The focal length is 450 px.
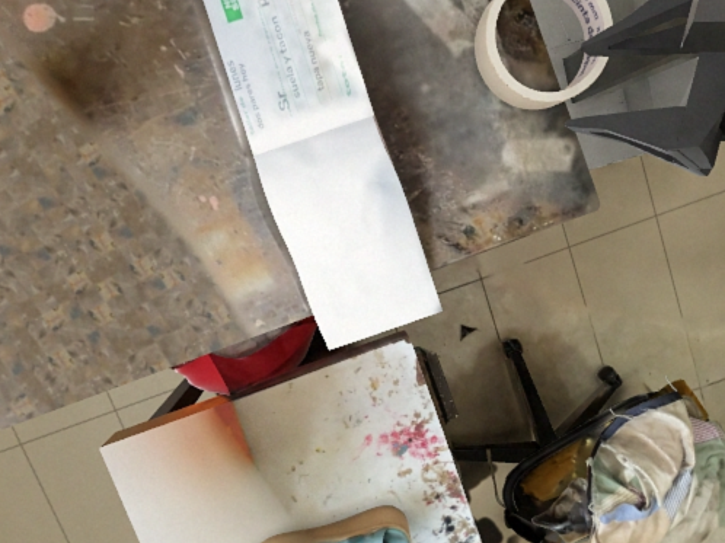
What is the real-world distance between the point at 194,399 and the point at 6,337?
66.0 cm

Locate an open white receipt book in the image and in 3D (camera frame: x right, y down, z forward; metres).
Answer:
(337, 207), at (-0.019, -0.049, 0.343)

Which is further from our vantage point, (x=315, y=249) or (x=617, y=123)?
(x=315, y=249)

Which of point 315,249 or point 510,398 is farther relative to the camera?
point 510,398

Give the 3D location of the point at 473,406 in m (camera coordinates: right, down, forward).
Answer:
(0.391, 0.471, 1.597)

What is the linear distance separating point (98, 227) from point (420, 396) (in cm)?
56.2

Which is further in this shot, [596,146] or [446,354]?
[446,354]

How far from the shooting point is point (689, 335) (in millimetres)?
1610

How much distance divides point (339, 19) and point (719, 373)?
1936 millimetres

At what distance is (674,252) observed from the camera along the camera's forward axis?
1.563m

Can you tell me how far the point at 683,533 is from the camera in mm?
911

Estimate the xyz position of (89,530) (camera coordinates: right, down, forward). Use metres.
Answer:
(-0.921, 0.873, 1.573)

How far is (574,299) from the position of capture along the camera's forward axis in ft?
5.131

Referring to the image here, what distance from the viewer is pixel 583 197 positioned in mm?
368

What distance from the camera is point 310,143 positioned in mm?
338

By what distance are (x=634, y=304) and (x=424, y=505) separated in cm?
119.9

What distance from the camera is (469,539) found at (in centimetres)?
79.1

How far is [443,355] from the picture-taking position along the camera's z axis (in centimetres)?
156.3
